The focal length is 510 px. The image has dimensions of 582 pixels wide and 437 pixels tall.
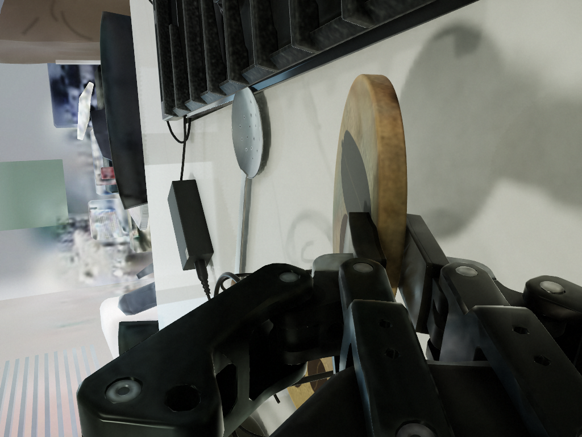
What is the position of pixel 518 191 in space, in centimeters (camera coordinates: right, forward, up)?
(9.7, 21.7, 1.1)

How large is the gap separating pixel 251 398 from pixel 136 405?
39 mm

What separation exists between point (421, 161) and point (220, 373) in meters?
0.193

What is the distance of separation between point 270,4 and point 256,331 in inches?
12.20

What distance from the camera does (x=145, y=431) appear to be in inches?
3.03

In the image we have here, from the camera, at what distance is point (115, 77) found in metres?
1.137

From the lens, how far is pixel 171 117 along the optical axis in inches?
25.70

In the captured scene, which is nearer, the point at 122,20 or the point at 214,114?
the point at 214,114

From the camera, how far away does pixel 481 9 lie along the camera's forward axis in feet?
0.738

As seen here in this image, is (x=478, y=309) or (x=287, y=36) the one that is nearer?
(x=478, y=309)

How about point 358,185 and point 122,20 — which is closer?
point 358,185

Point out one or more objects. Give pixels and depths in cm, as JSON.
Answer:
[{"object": "black stove grate", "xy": [173, 95], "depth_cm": 63.6}, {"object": "skimmer", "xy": [248, 167], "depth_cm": 48.5}, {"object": "black power adapter", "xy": [188, 206], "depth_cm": 64.9}]

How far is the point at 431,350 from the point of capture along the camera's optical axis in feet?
0.434

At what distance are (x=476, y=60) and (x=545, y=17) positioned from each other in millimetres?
36

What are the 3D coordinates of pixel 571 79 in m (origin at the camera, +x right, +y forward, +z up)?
(0.105, 0.191, 0.052)

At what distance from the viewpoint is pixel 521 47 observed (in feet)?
0.684

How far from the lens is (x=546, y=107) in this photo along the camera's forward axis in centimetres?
20.1

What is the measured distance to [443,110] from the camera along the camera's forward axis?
0.827ft
